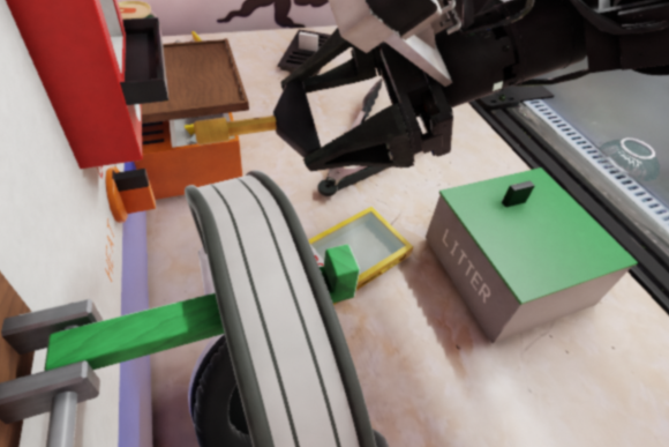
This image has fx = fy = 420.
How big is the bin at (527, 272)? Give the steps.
True size ≈ 14.8 cm
Edges: (456, 286), (581, 207)
Size in the image = √((581 − 456)² + (286 − 207)²) = 148 px
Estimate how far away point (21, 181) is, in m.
0.17
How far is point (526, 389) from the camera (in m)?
0.37
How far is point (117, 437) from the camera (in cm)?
23.1
